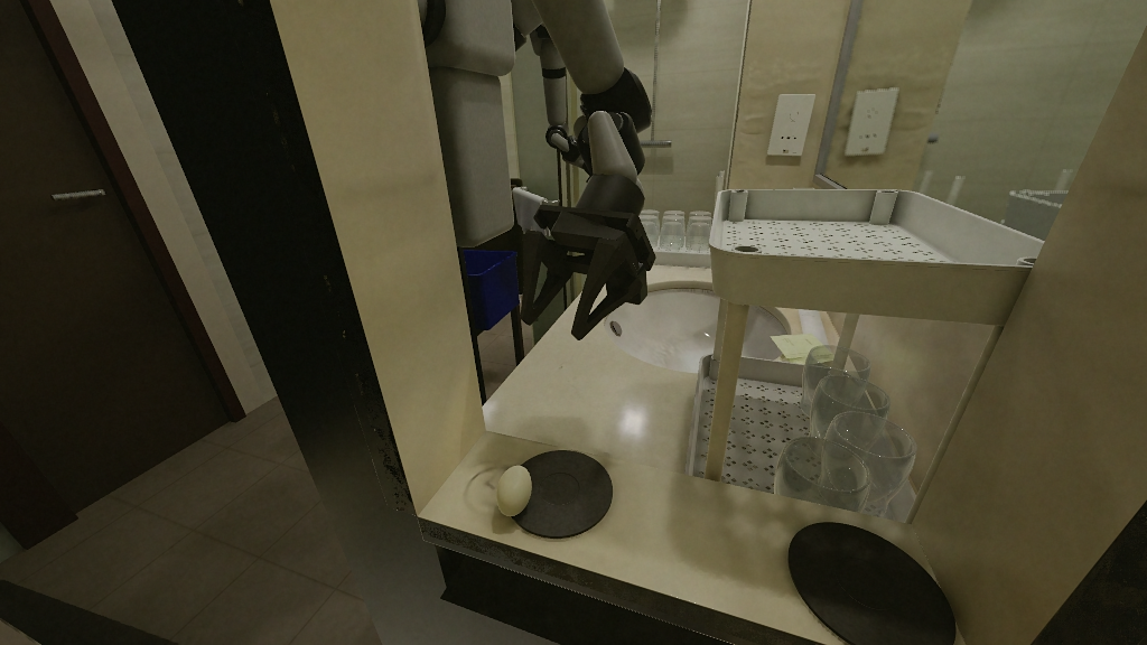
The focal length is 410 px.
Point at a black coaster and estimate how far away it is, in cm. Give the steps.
Position in the image: (851, 561)
Opposite edges: (793, 583), (936, 583)
Size in pixels = 936 − 793 = 143 px
Physical size ≈ 9.2 cm
Distance from the camera = focal length × physical size ÷ size in pixels = 410 × 9.2 ÷ 143 = 26.4 cm
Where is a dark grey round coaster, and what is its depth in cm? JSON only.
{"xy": [580, 494], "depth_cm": 34.0}
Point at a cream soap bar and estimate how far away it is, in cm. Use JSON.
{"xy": [512, 480], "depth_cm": 32.1}
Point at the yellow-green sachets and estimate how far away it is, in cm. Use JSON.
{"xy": [793, 349], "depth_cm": 67.3}
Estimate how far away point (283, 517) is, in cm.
134.3
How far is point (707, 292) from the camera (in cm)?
103.3
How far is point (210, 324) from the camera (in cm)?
168.1
